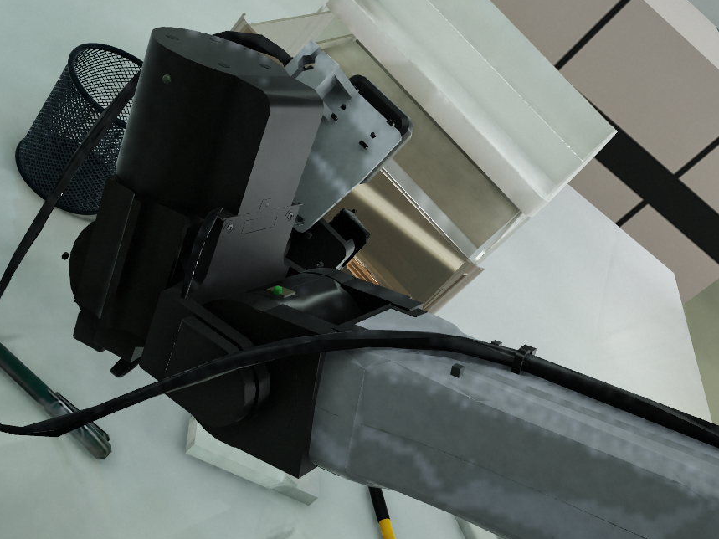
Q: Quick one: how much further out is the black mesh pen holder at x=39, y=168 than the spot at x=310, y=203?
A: Approximately 0.197 m
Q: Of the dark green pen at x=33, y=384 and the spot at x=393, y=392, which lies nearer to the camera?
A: The spot at x=393, y=392
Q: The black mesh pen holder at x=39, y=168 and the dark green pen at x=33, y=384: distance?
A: Approximately 0.178 m
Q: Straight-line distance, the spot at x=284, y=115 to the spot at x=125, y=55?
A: Approximately 0.369 m
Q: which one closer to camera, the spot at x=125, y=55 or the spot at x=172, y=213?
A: The spot at x=172, y=213
